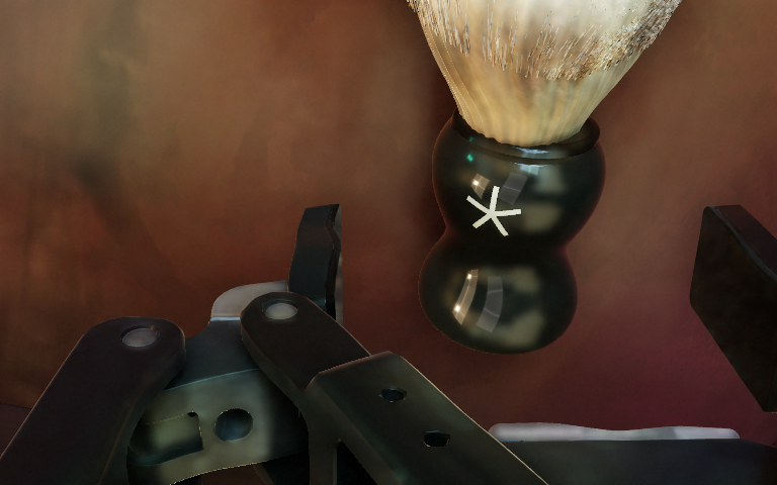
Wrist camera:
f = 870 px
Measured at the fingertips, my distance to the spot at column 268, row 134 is 5.8 centimeters.
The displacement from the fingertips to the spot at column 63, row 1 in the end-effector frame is 9.0 centimeters to the left, 4.3 centimeters up and 2.0 centimeters forward.
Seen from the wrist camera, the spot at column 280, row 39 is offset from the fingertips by 4.7 centimeters to the left.
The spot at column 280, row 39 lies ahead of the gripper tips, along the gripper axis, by 2.2 centimeters.
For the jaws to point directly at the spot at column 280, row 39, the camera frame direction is up.
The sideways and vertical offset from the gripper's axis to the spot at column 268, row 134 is 5.1 centimeters to the left and 1.4 centimeters up.
